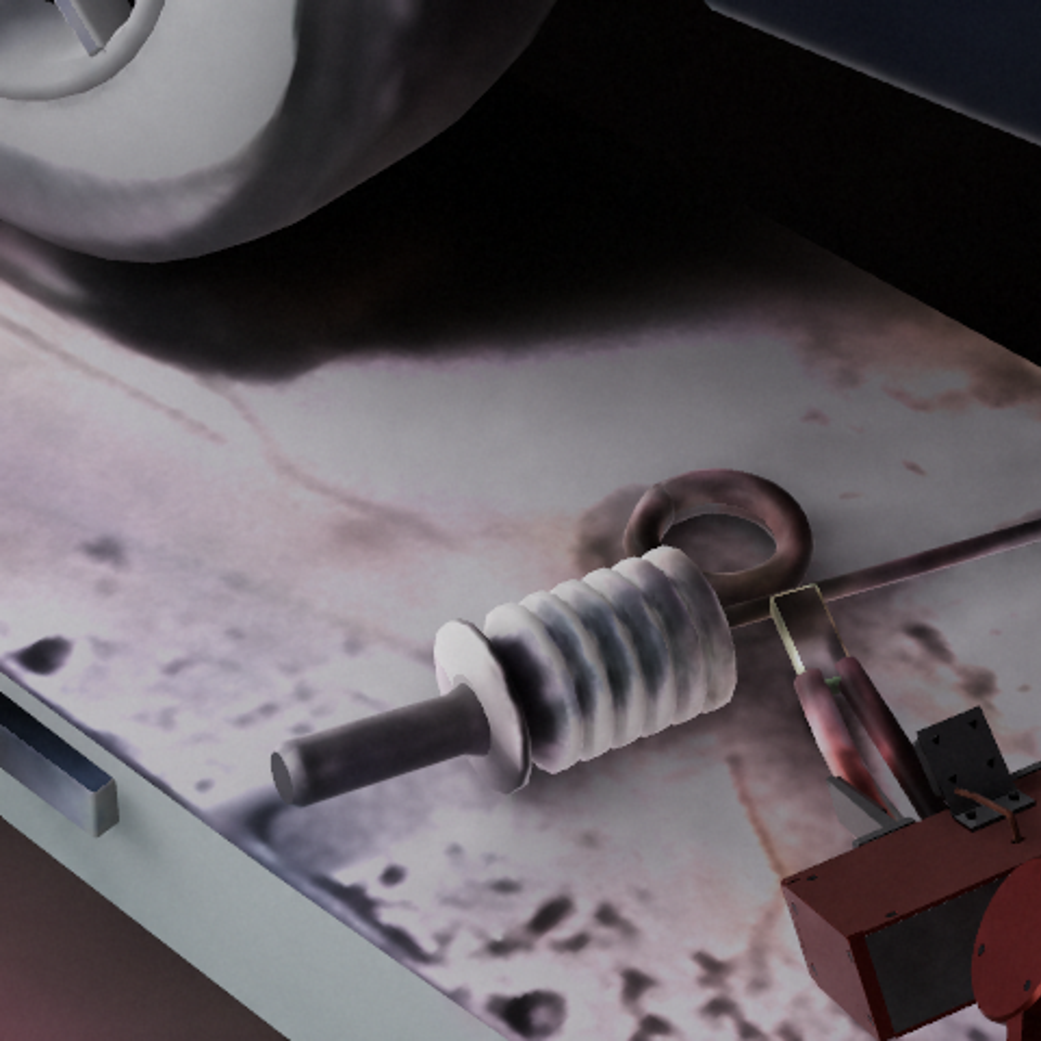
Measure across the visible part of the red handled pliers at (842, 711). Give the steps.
Physical span ≈ 3.3 cm
Edge pixels: (811, 730), (878, 692)
Span in the image = √((878 − 811)² + (730 − 692)²) = 77 px
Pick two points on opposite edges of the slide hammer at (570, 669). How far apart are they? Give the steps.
Physical span ≈ 20.9 cm
Edge pixels: (277, 790), (730, 605)
Span in the image = √((730 − 277)² + (790 − 605)²) = 489 px
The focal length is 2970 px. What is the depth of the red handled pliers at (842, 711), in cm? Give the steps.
Distance from the camera = focal length × physical span / span in the image = 2970 × 3.3 / 77 = 127.3 cm
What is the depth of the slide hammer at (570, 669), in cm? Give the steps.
Distance from the camera = focal length × physical span / span in the image = 2970 × 20.9 / 489 = 126.9 cm
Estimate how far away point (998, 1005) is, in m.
0.90
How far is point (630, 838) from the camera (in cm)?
126.9
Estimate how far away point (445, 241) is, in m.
1.56
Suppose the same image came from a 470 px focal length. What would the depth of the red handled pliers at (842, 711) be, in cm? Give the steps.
Distance from the camera = focal length × physical span / span in the image = 470 × 3.3 / 77 = 20.1 cm
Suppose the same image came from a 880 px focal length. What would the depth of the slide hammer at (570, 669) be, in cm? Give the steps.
Distance from the camera = focal length × physical span / span in the image = 880 × 20.9 / 489 = 37.6 cm
